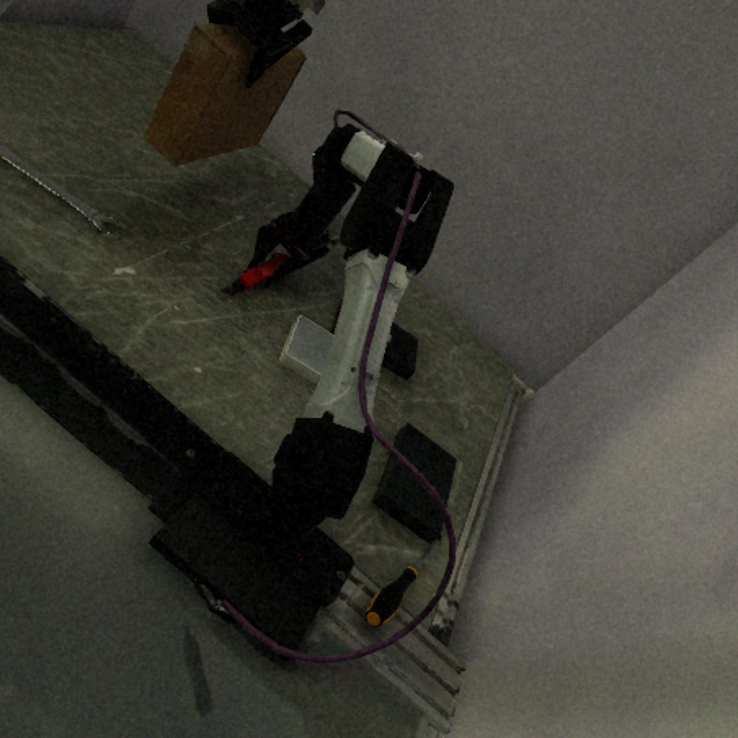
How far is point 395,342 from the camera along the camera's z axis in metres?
1.065

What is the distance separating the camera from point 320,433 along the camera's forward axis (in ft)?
1.996

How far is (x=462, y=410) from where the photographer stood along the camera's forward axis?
1.101m

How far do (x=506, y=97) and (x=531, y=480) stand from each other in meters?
0.694

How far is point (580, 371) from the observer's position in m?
1.191

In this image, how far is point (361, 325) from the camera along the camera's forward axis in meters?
0.645

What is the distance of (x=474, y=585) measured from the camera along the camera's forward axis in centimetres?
88.3

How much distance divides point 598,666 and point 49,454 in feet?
1.842

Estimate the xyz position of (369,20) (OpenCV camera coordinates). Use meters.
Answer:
(0.002, -0.659, 1.131)

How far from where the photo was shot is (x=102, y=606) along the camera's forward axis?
0.555 meters

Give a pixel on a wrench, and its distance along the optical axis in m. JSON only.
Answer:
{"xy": [51, 186], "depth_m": 0.839}

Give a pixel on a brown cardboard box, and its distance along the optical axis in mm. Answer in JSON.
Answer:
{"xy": [224, 106], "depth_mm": 899}

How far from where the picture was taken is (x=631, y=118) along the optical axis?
3.426ft

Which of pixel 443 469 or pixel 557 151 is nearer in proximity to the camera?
pixel 443 469

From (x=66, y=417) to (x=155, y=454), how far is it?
0.324 feet

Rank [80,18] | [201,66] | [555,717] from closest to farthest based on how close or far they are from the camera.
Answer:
[555,717]
[201,66]
[80,18]

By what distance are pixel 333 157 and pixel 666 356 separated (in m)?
0.579

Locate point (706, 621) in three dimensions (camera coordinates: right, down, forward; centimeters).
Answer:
(27.6, 20.6, 49.4)

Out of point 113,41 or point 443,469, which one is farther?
point 113,41
